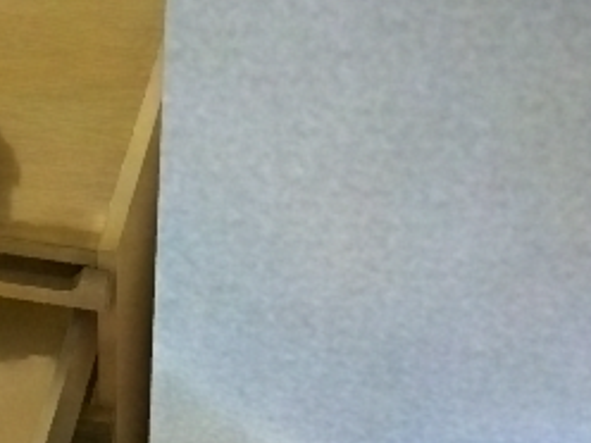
When point [77, 377] and point [427, 351] are compared by camera distance, the farther is point [77, 377].
The distance from point [344, 241] to point [48, 63] is 0.661 meters.
From the viewpoint of this photo, point [344, 241] is 0.827 meters away.
The estimated depth of point [108, 46] from the camera is 1.435 meters.
The depth of point [301, 246] is 0.835 meters.
The distance between the lens and point [468, 313] is 0.849 meters.
The z-distance from the camera to point [48, 63] is 1.408 meters.
